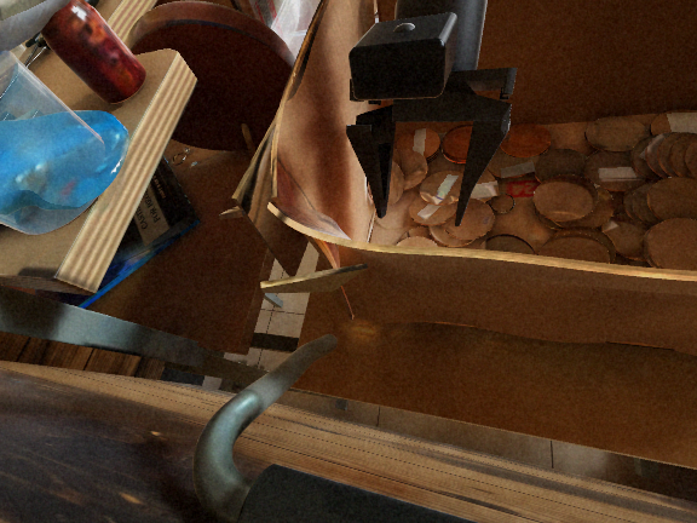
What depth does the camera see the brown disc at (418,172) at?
Roughly 37 cm.
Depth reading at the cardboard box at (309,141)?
Roughly 23 cm.
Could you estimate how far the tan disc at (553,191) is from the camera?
Roughly 32 cm.
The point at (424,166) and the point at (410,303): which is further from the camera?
The point at (424,166).
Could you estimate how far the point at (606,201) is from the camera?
Roughly 30 cm.
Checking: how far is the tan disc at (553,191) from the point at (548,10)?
Roughly 15 cm.
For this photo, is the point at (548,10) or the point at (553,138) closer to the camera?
The point at (548,10).
